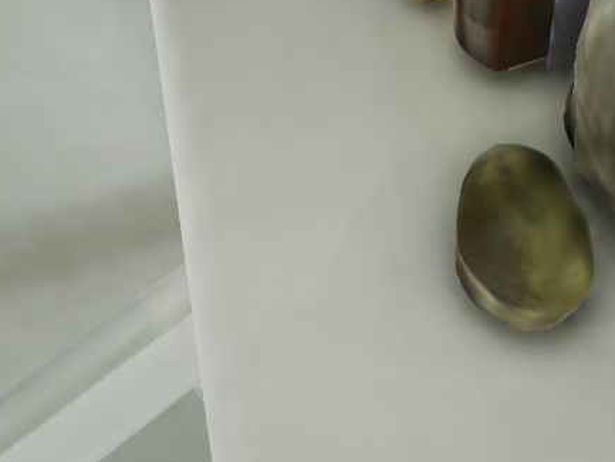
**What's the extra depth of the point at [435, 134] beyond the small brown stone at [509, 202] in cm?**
4.9 cm.

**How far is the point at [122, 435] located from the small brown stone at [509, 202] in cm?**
27.1 cm.

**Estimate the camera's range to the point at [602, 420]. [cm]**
14.7 cm.

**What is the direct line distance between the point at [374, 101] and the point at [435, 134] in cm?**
2.0 cm.

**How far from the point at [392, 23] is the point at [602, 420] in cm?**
12.8 cm.

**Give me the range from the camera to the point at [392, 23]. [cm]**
22.4 cm.

